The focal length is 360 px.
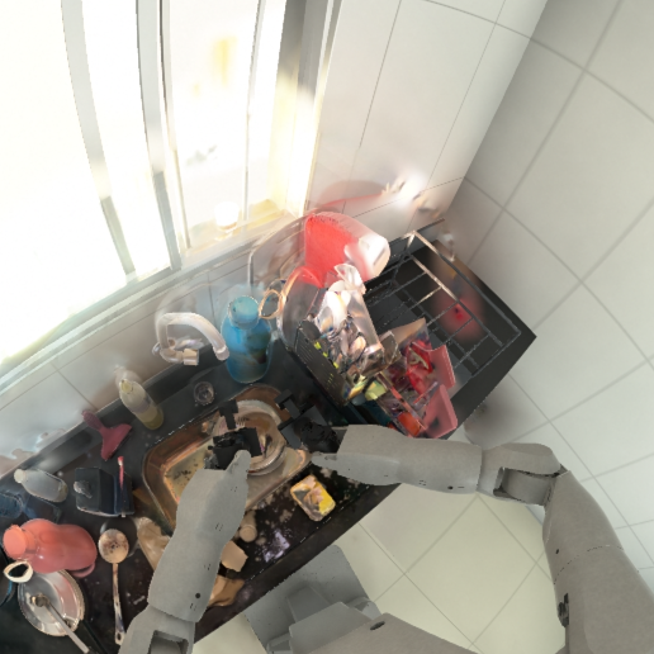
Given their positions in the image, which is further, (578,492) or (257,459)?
(257,459)

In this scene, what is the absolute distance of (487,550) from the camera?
1.612m

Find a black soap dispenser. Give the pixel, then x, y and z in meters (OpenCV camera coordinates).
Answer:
(102,479), at (-0.533, 0.351, 0.688)

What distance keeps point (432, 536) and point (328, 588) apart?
0.683 m

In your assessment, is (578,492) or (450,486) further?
(450,486)

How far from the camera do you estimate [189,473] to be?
3.248 ft

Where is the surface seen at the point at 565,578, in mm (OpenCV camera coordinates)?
(300, 307, 304)

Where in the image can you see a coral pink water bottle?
[57,553]

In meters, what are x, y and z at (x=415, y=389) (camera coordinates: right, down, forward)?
(0.226, 0.159, 0.903)

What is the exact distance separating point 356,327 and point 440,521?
1539 millimetres

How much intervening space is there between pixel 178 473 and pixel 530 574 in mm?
2014

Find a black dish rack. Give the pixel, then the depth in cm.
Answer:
(383, 320), 118.7 cm

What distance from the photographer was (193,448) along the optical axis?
1029 mm

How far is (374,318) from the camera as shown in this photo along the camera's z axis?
3.882 feet

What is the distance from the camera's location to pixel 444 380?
86.6cm

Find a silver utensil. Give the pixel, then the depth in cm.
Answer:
(53, 615), 49.9 cm

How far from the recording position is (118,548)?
69.4 cm

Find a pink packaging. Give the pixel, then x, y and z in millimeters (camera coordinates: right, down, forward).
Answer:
(439, 369), at (276, 102, 860)

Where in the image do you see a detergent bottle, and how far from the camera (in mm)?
(151, 420), 847 mm

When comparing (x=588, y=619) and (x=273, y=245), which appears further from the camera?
(x=273, y=245)

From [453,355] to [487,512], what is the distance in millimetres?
1222

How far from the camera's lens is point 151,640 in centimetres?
37.4

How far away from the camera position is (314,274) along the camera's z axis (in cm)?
82.9
